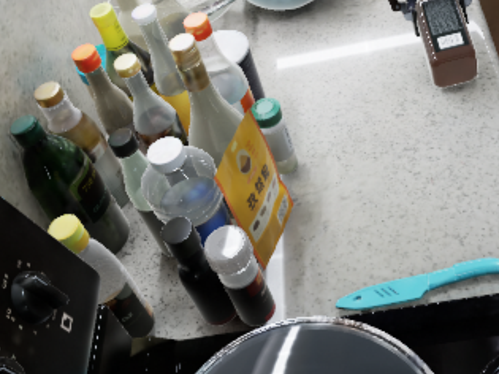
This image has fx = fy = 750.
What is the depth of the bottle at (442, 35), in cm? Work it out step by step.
Actual size ≈ 6.4 cm
Edges: (421, 41), (467, 28)
Apparent size = sqrt((467 - 421)^2 + (41 - 28)^2) = 48 px
Depth = focal length * actual size / apparent size = 750 * 6.4 / 48 = 100.0 cm
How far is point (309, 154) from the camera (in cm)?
104.4
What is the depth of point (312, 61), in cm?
118.1
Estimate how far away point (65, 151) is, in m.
0.895
